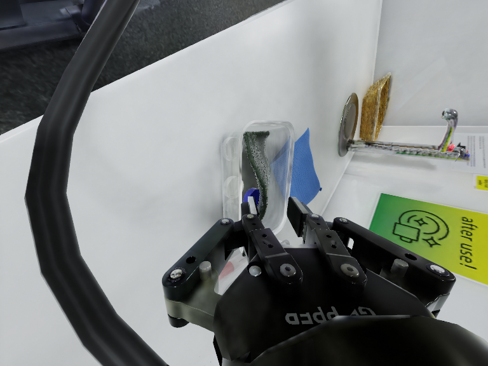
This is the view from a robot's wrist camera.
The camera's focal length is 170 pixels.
Q1. Sighting down the gripper, is the dark green cloth at <256, 141> within 3.5 centimetres of that line?
Options: No | Yes
A1. No

Q2. How do I get my jaws over to the surface at <162, 248>? Need all three directions.
Options: 12.0 centimetres to the right; 5.7 centimetres down; 0.9 centimetres forward | 12.0 centimetres to the left; 5.7 centimetres up; 0.9 centimetres forward | 12.0 centimetres to the right; 5.7 centimetres up; 0.9 centimetres forward | 12.0 centimetres to the left; 5.7 centimetres down; 0.9 centimetres forward
A2. 12.0 centimetres to the left; 5.7 centimetres down; 0.9 centimetres forward

Q3. Gripper-to-surface at <277, 103> alignment offset, please.
Options: 3.6 centimetres to the right; 11.2 centimetres up | 3.6 centimetres to the right; 11.2 centimetres down | 3.6 centimetres to the left; 11.2 centimetres down | 3.6 centimetres to the left; 11.2 centimetres up
A3. 3.6 centimetres to the right; 11.2 centimetres up

Q4. How much space is there between your fingertips and the surface at <307, 193>?
Options: 53.2 centimetres | 27.0 centimetres
A4. 27.0 centimetres

Q5. What distance along the pointing axis separates the jaws from the dark green cloth at <256, 141>?
Options: 14.9 centimetres | 7.3 centimetres | 10.4 centimetres | 5.1 centimetres
A5. 7.3 centimetres

Q6. How far must you still advance to be level with the surface at <277, 103>?
Options: 16.0 centimetres | 11.3 centimetres | 8.0 centimetres
A6. 16.0 centimetres

